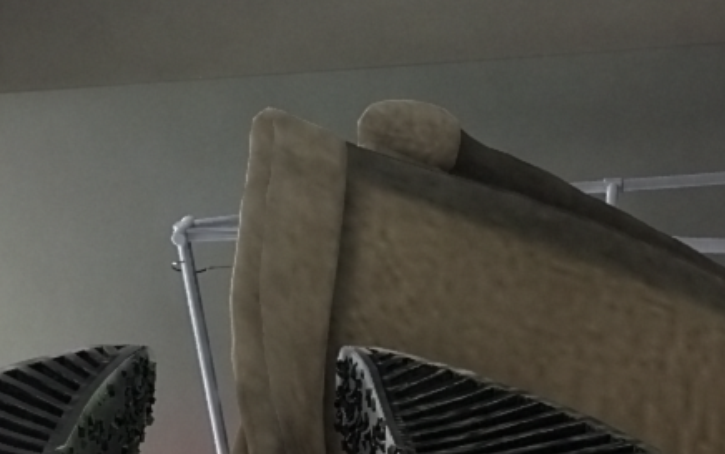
For this image, determine the depth of the spot at pixel (x=350, y=248). Roughly is fine. Reply in plain English.
Along the camera's viewing axis, the spot at pixel (x=350, y=248) is 9 in out.
Work out how far the rack near (x=192, y=231) is from the camera's viewpoint. Roughly is fine. Reply in plain English.
In camera coordinates, the rack near (x=192, y=231) has a depth of 79 in.
How far from the camera would you say the spot at pixel (x=40, y=439) is? Roughly is fine. Reply in plain English.
From the viewpoint of this photo, the spot at pixel (x=40, y=439) is 6 in away.
Distance of the spot at pixel (x=10, y=418) from the lens? Roughly is fine. Reply in plain English.
The camera sees the spot at pixel (x=10, y=418) at a depth of 6 in.
What distance separates the rack near (x=192, y=231) from the spot at pixel (x=350, y=248)? Roughly is fine. Reply in plain English.
Measured point to point, the rack near (x=192, y=231) and the spot at pixel (x=350, y=248) are 70 in apart.
Estimate how far from the lens the spot at pixel (x=614, y=147) is. Roughly is fine. Reply in plain English.
Seen from the camera, the spot at pixel (x=614, y=147) lies at a depth of 83 in.
Determine whether the spot at pixel (x=646, y=80) is positioned farther from the camera than the spot at pixel (x=310, y=366).
yes
In this picture, how far from the camera is the spot at pixel (x=419, y=301)? Roughly is fine. Reply in plain English.
The camera is separated from the spot at pixel (x=419, y=301) by 9 in.
